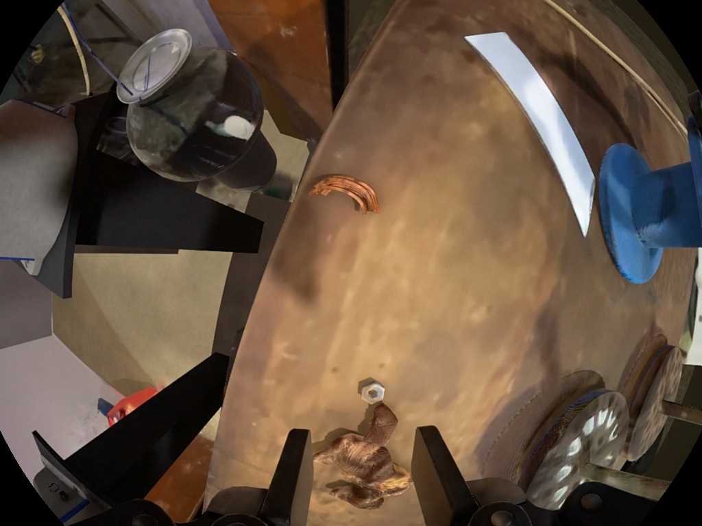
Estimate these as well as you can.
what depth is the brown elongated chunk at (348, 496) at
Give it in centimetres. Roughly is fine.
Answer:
Roughly 14 cm from the viewpoint.
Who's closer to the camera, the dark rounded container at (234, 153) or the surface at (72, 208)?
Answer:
The surface at (72, 208) is closer.
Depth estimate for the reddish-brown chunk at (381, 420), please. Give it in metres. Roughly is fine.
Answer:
Somewhere near 0.14 m.
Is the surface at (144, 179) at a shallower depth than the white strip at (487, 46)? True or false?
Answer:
False.
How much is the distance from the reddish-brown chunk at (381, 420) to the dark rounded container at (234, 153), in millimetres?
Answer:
Estimated: 676 mm.
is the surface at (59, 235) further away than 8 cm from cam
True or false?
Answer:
True.
